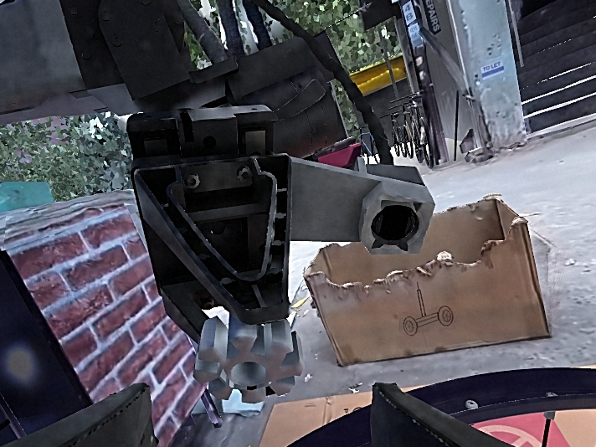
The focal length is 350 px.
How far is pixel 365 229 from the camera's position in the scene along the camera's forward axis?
0.582ft

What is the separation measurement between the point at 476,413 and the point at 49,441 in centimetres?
18.8

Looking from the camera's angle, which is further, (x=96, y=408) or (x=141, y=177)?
(x=141, y=177)

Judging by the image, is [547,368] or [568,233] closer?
[547,368]

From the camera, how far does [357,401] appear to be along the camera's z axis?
97.0 centimetres

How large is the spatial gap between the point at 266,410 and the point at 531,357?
0.776 m

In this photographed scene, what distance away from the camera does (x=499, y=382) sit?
0.198 metres

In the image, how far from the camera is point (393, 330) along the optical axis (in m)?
1.136

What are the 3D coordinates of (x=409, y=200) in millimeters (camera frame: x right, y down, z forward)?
(50, -9, 168)

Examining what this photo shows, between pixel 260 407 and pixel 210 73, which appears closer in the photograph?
pixel 210 73

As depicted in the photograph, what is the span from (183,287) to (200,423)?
3.947 feet

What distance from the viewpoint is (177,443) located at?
1.046m

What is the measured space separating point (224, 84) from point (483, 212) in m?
1.270

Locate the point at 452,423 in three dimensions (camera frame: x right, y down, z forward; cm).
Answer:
(2.4, 3.2, 5.4)

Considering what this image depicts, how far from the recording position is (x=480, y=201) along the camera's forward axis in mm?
1304

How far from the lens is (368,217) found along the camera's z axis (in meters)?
0.173

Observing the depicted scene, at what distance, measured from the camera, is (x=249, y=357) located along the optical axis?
0.302 feet
